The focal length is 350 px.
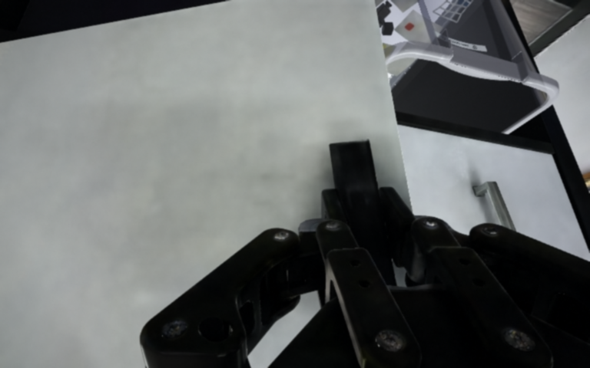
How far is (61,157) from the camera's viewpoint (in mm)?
235

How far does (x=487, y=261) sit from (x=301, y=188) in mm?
101

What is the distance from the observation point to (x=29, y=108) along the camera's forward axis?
0.858 feet

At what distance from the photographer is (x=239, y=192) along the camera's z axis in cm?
19.9

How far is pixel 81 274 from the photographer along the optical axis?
19.4 cm

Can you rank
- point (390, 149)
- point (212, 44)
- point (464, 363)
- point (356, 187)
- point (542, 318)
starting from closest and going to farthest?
point (464, 363)
point (542, 318)
point (356, 187)
point (390, 149)
point (212, 44)

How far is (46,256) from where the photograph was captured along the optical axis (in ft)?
0.667

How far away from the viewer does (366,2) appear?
9.66 inches

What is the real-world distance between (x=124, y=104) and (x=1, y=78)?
0.421 feet

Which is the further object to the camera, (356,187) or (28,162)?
(28,162)

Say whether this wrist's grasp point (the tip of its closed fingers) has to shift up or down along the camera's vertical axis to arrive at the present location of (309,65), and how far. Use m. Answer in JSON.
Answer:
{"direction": "up", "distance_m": 0.089}

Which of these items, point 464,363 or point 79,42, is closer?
point 464,363

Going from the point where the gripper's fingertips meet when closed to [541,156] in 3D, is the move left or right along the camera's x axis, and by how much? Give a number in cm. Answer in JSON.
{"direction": "right", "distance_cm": 32.3}

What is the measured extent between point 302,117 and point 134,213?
11.5 centimetres

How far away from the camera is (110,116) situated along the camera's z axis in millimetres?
243

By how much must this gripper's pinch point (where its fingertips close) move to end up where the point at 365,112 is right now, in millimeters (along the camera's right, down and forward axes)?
(12, -54, 38)

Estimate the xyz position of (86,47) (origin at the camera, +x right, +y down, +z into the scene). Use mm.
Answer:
(-169, -111, 281)

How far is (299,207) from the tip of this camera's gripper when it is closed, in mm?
34

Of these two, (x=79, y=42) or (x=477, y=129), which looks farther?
(x=477, y=129)

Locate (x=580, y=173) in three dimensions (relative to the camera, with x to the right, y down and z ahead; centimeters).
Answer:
(41.4, -1.5, 50.5)

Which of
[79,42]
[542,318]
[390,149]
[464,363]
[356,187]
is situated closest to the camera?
[464,363]

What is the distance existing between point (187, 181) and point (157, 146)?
0.036 meters

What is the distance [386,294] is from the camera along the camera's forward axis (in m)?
0.081

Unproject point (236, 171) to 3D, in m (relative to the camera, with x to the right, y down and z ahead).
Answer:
(-0.034, -0.007, 0.205)

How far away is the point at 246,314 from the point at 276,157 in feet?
0.378

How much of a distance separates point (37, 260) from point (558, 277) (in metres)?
0.249

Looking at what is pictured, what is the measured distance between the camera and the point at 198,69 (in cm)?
24.7
